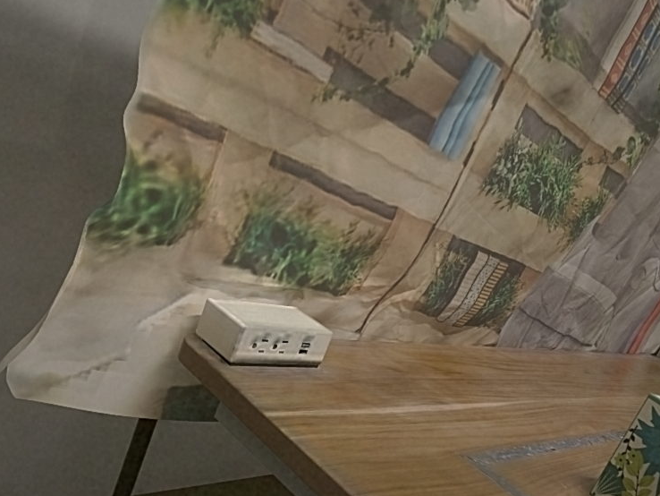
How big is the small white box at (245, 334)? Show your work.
True size: about 15.4 cm
Edge pixels: (196, 329), (328, 343)
Apparent size = sqrt((328 - 196)^2 + (343 - 329)^2) = 133 px
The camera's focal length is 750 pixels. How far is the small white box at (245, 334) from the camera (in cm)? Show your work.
Depth = focal length * true size / apparent size = 750 * 15.4 / 133 = 86.8 cm
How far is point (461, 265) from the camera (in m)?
1.085
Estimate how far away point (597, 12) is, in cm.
97.3
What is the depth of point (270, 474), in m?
2.411
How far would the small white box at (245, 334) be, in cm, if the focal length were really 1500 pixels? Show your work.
Depth = focal length * true size / apparent size = 1500 * 15.4 / 133 = 173.7 cm
